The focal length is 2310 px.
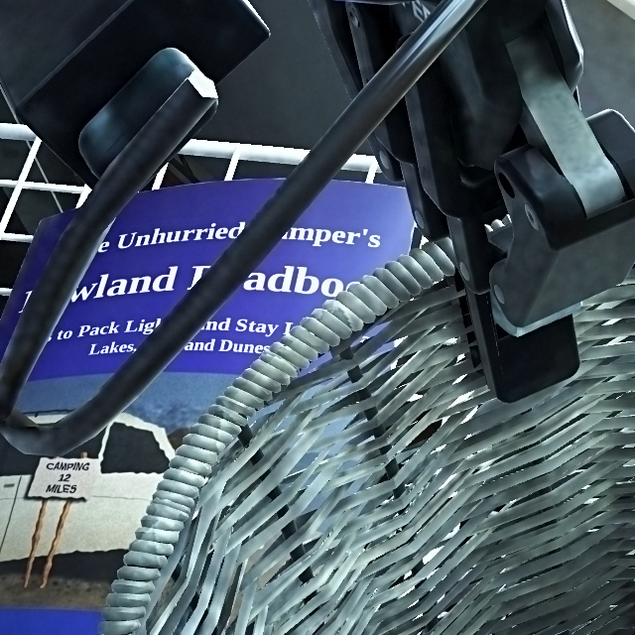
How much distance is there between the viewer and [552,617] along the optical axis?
610 mm

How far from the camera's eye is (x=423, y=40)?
0.315 metres

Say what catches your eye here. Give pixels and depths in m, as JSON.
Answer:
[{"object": "white wire shelf", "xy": [19, 135], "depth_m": 0.915}, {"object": "grey wicker basket", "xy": [516, 445], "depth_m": 0.564}]

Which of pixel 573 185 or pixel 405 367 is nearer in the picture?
pixel 573 185

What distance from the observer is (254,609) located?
0.522 meters

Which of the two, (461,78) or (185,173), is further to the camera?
(185,173)

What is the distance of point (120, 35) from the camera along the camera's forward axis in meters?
0.351

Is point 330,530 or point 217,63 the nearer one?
point 217,63

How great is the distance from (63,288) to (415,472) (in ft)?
0.746

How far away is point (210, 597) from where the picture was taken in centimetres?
50.4

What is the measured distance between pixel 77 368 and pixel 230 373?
57 mm

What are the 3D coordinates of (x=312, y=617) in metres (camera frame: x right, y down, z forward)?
(-0.001, 0.071, 0.543)

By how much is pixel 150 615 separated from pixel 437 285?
0.106 meters

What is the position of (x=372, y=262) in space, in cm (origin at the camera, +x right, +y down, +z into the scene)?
(1.9, -1.9, 80.5)

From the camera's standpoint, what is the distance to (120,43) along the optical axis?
0.352m

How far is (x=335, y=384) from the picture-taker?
0.524m

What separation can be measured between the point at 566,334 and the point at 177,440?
267 millimetres

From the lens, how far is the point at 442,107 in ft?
1.529
